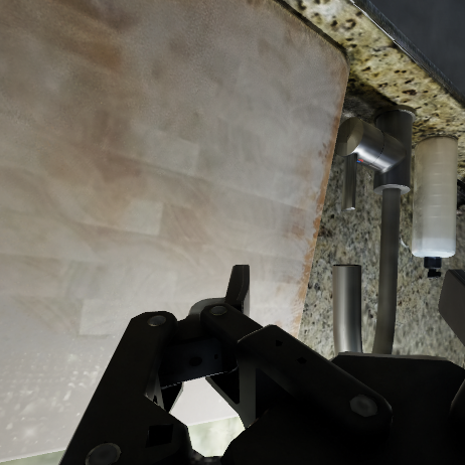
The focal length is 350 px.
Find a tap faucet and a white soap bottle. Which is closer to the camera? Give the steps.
Tap faucet: at (396, 165), depth ≈ 44.8 cm
White soap bottle: at (433, 199), depth ≈ 51.3 cm
Comparison: 44.8 < 51.3
Answer: tap faucet
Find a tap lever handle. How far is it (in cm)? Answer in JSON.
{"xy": [359, 137], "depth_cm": 40.2}
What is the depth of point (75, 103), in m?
0.22
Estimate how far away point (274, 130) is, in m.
0.32
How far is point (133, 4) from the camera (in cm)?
23.4
